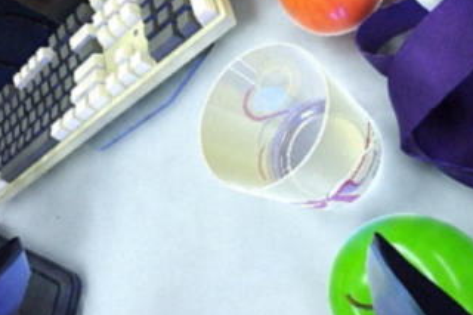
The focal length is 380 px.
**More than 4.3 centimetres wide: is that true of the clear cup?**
Yep.

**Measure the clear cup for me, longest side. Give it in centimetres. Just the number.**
10.8

